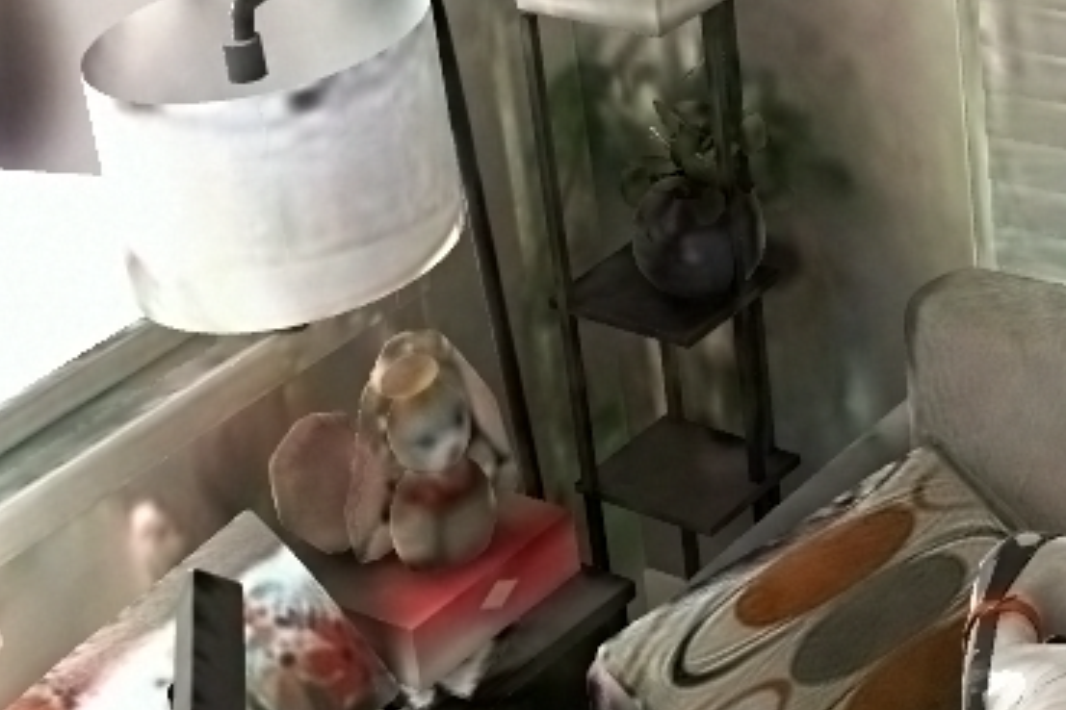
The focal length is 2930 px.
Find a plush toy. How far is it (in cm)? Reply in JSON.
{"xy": [449, 515], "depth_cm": 320.1}
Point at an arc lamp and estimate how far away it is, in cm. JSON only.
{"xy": [249, 200], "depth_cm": 281.6}
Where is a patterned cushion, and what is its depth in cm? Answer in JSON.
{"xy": [868, 659], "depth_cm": 301.1}
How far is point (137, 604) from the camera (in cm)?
287.3
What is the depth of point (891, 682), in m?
3.009
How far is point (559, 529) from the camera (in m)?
3.314
